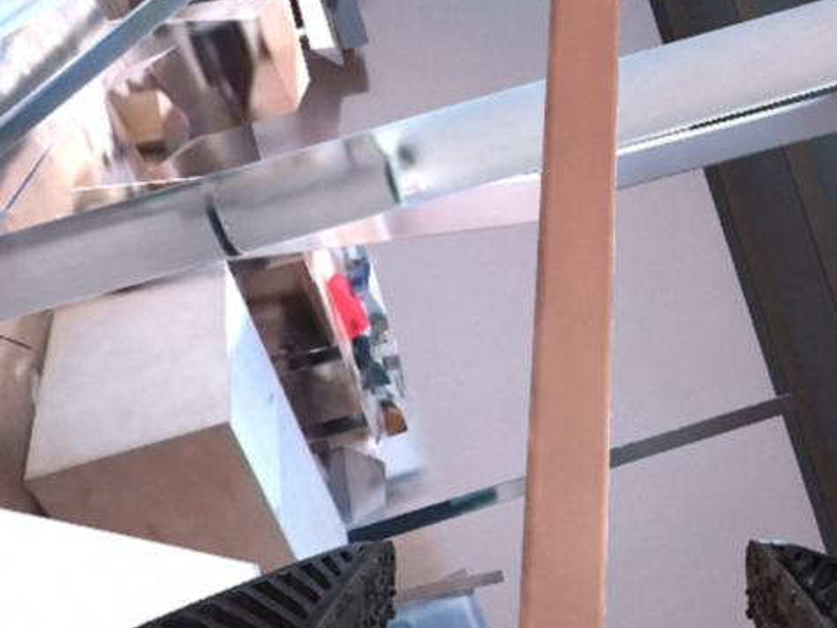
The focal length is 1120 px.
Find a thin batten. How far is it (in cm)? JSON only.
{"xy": [566, 346], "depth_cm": 18.3}
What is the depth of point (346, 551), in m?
0.142
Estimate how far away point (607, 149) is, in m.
0.197
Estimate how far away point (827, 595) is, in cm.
12.9
